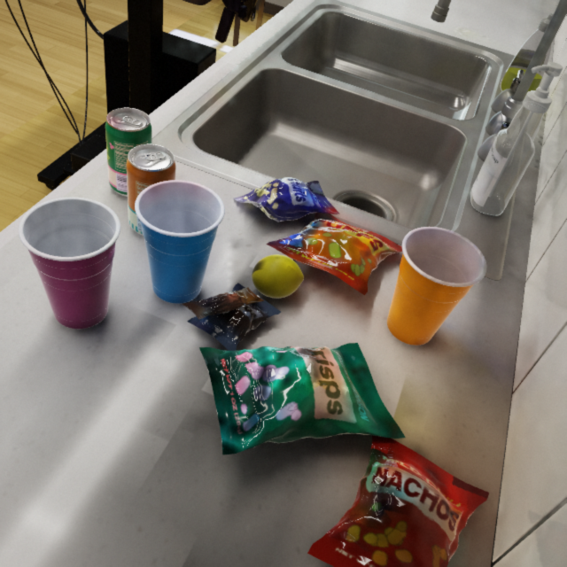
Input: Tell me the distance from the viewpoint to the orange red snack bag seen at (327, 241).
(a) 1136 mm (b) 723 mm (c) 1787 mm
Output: b
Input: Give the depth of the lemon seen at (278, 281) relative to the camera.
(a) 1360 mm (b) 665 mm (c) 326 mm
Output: b
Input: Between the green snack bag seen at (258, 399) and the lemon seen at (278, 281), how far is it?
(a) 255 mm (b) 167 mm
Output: b
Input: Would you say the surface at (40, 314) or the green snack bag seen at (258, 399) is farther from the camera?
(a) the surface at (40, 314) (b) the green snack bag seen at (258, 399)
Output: a
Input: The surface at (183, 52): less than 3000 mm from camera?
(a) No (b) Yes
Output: b
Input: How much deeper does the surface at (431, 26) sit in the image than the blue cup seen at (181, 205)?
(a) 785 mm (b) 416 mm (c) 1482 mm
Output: a
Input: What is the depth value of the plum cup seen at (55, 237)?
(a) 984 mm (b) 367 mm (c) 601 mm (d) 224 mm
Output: c
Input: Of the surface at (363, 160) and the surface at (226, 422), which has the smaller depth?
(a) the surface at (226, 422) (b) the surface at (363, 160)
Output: a
